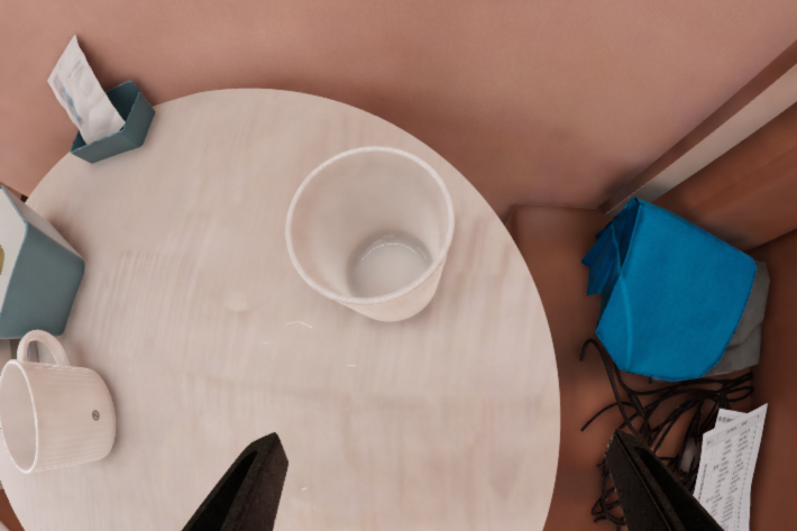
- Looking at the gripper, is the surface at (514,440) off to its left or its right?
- It's right for the surface at (514,440).
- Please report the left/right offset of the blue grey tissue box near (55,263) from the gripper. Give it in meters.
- Close to 0.360 m left.
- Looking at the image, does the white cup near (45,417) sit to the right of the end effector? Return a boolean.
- False
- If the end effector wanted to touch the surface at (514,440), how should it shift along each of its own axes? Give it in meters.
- The TCP reaches the surface at (514,440) after a tool-frame translation of 0.048 m right, 0.096 m down and 0.094 m forward.
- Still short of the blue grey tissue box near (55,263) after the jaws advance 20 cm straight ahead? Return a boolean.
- False
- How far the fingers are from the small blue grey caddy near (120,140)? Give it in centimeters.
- The small blue grey caddy near (120,140) is 41.8 cm away.
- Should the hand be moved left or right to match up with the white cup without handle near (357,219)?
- Left, that's it.
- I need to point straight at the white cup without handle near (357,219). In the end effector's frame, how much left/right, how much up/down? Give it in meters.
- To line the gripper up with the white cup without handle near (357,219) in its own frame, it should move 0.053 m left and 0.041 m up.
